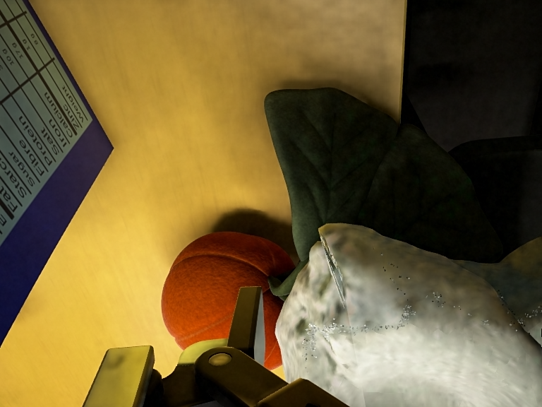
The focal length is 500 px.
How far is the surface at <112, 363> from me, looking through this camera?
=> 10.6 centimeters, roughly.
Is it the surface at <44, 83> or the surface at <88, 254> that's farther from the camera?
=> The surface at <88, 254> is further away.
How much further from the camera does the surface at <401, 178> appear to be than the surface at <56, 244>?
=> The surface at <401, 178> sits 4.1 centimeters further back.
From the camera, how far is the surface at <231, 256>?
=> 25.3 centimeters.
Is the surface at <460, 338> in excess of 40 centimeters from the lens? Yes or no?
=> No
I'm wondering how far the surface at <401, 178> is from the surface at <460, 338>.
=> About 10.3 centimeters, straight-line.
